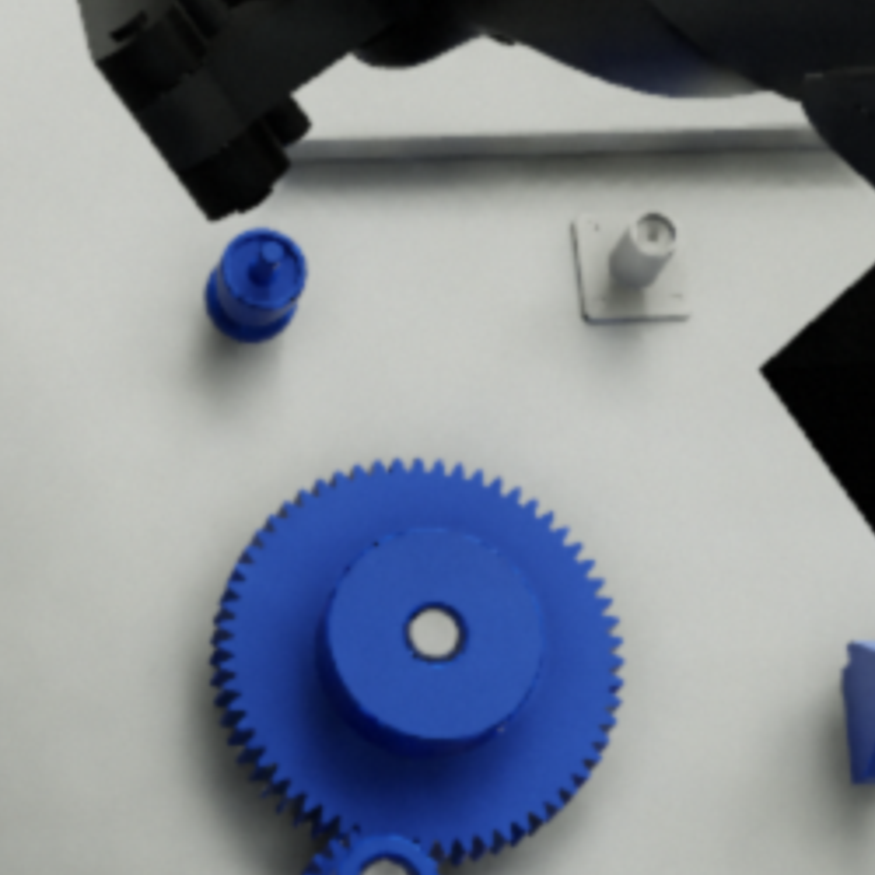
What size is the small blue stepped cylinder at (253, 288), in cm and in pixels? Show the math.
Real size ≈ 1.8 cm
Edges: (231, 335), (281, 234)
Size in the image = sqrt((281 - 231)^2 + (335 - 234)^2) = 113 px
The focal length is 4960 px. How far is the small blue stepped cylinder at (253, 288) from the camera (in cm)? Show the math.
Depth = focal length * real size / size in the image = 4960 * 1.8 / 113 = 79.0 cm
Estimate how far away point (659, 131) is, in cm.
78.7
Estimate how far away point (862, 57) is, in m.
0.50
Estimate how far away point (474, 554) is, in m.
0.75
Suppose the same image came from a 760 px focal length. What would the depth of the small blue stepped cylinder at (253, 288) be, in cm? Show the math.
Depth = focal length * real size / size in the image = 760 * 1.8 / 113 = 12.1 cm
